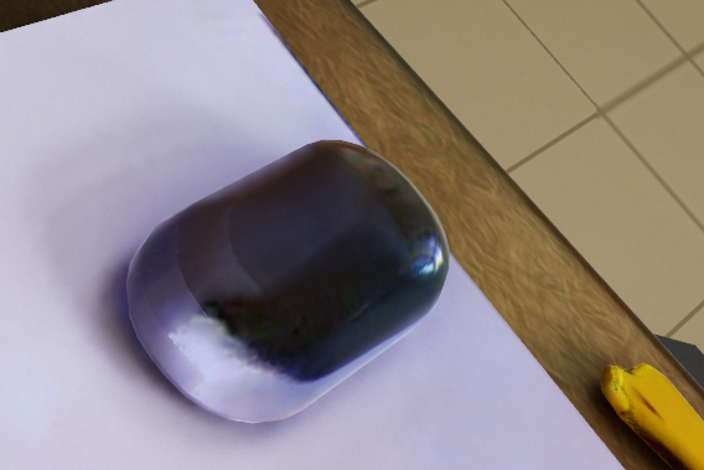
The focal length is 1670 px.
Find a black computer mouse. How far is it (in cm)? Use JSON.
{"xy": [255, 290], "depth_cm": 42.2}
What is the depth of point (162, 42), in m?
0.51
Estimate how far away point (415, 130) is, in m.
0.55
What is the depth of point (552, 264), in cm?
55.1
